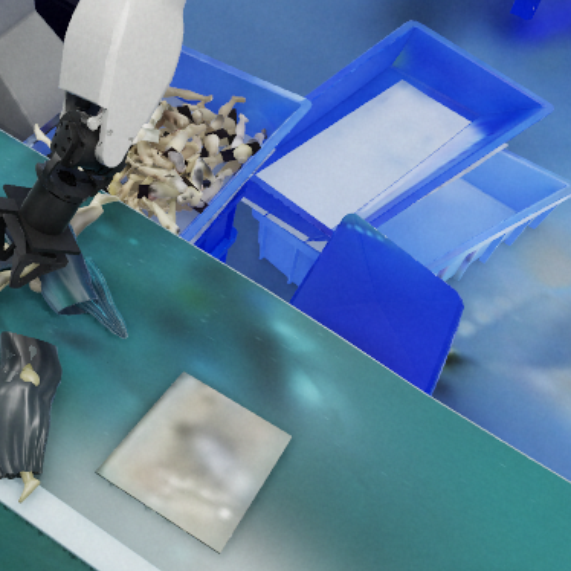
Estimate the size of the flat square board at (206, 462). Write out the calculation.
True size ≈ 16.7 cm
Edges: (140, 420), (256, 495)
Size in pixels = √((256 − 140)² + (495 − 420)²) = 138 px
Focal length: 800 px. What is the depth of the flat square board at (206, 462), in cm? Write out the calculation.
Depth = focal length × true size / size in pixels = 800 × 16.7 / 138 = 96.8 cm
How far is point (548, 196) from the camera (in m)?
2.08
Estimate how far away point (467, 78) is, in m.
2.12
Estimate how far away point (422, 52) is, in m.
2.16
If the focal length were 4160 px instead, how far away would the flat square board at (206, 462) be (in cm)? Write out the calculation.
Depth = focal length × true size / size in pixels = 4160 × 16.7 / 138 = 503.4 cm
